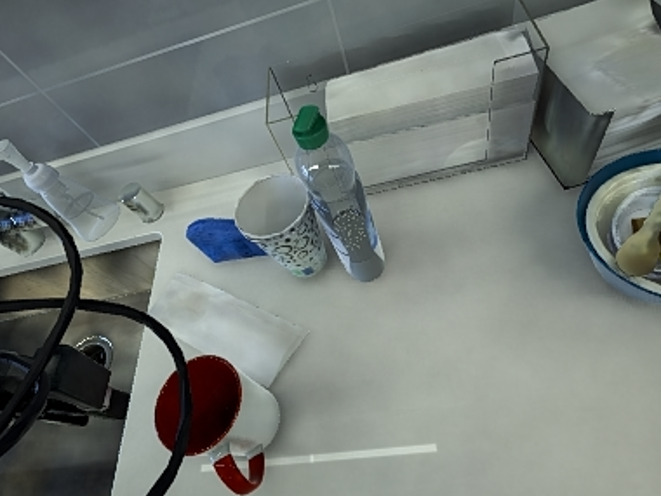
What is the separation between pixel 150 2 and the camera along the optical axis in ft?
1.54

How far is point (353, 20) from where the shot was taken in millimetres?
493

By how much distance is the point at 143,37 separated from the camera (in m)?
0.50

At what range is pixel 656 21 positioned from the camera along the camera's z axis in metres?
0.45

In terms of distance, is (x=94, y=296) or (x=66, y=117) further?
(x=94, y=296)

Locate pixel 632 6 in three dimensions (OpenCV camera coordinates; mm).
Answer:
(346, -273, 449)

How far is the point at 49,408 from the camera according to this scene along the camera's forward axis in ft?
0.83

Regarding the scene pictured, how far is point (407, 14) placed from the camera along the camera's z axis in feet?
1.61

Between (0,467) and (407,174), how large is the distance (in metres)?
0.87

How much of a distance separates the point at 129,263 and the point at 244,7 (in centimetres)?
47.5

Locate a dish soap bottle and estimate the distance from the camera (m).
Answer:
[331,167], 0.338 m

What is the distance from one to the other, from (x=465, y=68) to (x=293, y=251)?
0.28m

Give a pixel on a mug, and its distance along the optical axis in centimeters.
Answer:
(232, 406), 44.0 centimeters

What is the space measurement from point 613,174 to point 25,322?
109.8 cm

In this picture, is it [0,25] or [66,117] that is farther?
[66,117]

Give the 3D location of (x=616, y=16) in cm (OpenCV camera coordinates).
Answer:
(33.0, -26.3, 45.2)

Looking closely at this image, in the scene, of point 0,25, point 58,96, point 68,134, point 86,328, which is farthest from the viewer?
point 86,328

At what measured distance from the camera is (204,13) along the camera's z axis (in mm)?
480

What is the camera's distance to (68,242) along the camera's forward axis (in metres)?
0.17
